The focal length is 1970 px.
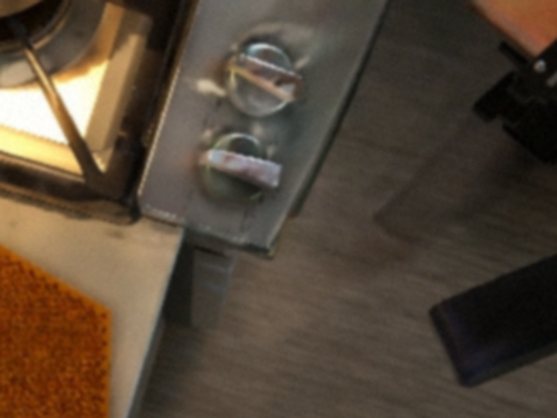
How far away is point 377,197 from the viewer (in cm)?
235.0

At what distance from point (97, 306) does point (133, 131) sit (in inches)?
5.04

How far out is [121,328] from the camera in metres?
1.415

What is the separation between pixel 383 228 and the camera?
2345 mm

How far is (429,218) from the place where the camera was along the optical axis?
7.707 feet

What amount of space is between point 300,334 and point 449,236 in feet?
0.698

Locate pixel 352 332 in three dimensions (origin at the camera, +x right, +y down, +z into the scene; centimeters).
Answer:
(8.8, 14.6, 232.6)

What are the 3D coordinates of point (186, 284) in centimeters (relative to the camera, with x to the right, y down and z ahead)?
(-8.7, 7.1, 184.9)

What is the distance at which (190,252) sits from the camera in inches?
62.67

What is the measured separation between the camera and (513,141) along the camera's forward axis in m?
2.367

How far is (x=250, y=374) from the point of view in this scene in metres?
2.313

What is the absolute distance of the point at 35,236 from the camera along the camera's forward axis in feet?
4.664

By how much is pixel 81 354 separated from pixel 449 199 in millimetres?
1016

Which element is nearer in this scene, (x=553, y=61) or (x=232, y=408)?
(x=553, y=61)

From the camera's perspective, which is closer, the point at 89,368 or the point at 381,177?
the point at 89,368

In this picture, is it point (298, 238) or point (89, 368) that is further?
point (298, 238)

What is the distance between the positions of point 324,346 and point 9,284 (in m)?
0.949
